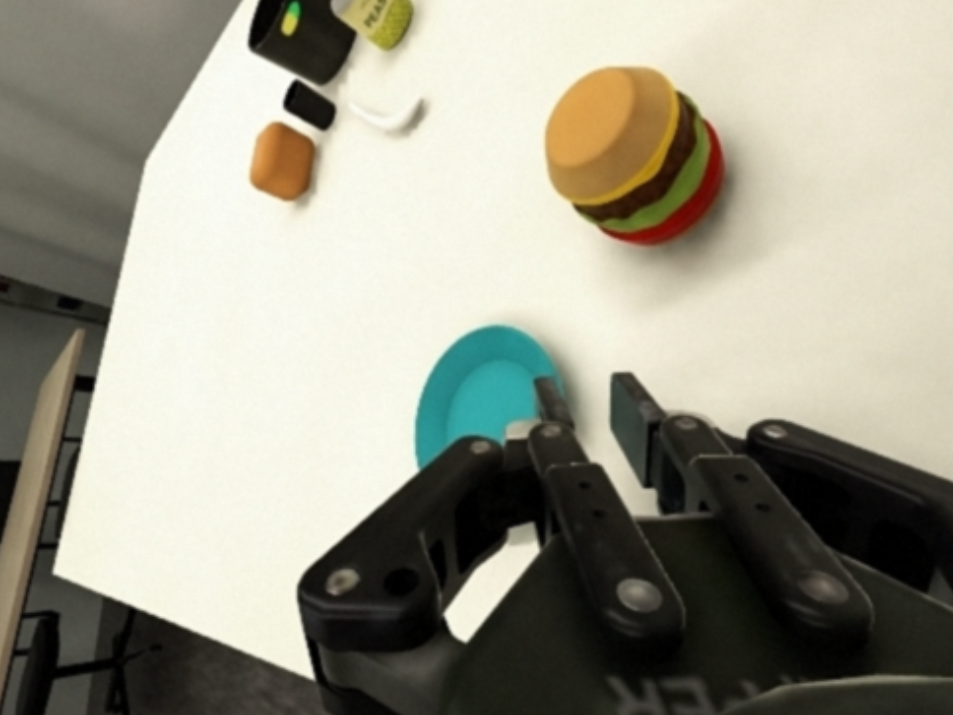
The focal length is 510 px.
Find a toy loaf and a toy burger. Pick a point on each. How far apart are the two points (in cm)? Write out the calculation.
Toy loaf: at (286, 168), depth ≈ 45.6 cm
Toy burger: at (646, 188), depth ≈ 17.0 cm
Difference across the image ≈ 24.5 cm
Depth difference = 45.6 − 17.0 = 28.6 cm
Distance = √(difference across the image² + depth difference²) = √(24.5² + 28.6²) = 37.7 cm
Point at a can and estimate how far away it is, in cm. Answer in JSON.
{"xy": [382, 24], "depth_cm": 39.6}
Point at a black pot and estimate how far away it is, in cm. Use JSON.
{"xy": [290, 24], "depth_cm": 44.2}
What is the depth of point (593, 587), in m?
0.075
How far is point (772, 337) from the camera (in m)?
0.169
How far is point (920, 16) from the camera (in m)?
0.160
